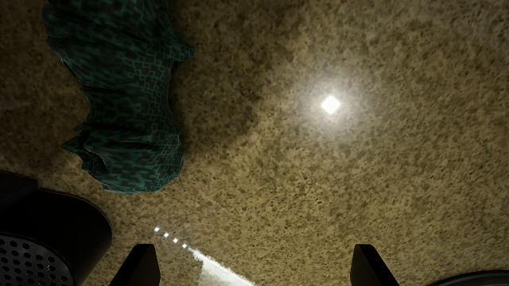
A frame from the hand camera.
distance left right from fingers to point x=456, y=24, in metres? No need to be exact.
About 0.16 m to the right, I think.
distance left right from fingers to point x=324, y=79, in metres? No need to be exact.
About 0.06 m to the right, I think.
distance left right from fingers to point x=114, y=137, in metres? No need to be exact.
About 0.09 m to the left, I think.
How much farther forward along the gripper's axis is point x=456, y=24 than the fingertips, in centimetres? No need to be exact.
Point x=456, y=24: 11 cm.
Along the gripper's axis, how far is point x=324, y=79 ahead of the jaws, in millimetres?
Approximately 111 mm.
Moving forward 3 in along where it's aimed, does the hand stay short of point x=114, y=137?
No.
